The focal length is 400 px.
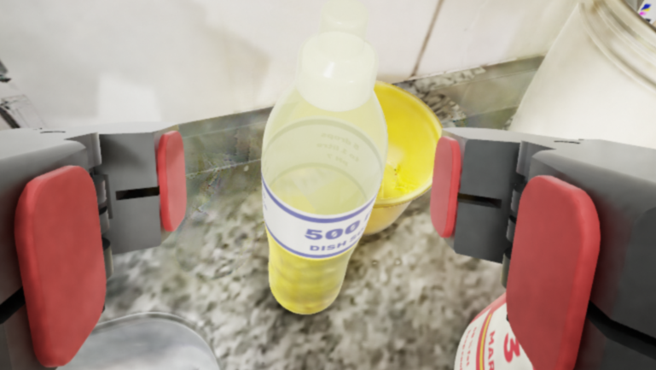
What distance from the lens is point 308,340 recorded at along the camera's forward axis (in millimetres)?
299

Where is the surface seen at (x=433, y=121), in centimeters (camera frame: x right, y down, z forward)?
(8.2, -4.9, 32.3)

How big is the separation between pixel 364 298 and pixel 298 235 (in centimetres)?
15.2

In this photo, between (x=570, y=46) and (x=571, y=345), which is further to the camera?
(x=570, y=46)

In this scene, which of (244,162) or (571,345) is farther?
(244,162)

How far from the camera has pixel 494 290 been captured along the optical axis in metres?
0.337

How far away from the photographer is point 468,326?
1.023 ft

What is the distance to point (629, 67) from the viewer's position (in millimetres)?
269

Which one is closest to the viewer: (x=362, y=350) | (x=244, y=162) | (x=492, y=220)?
(x=492, y=220)

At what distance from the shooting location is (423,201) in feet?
1.244

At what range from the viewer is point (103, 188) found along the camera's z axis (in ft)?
0.356

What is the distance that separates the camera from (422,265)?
343mm

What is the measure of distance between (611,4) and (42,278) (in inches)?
12.91

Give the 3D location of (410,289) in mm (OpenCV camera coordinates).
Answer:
(67, 85, 330)

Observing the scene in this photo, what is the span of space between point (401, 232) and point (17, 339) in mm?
320

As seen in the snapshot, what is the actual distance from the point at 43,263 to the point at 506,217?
0.387 feet

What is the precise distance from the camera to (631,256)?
0.184ft
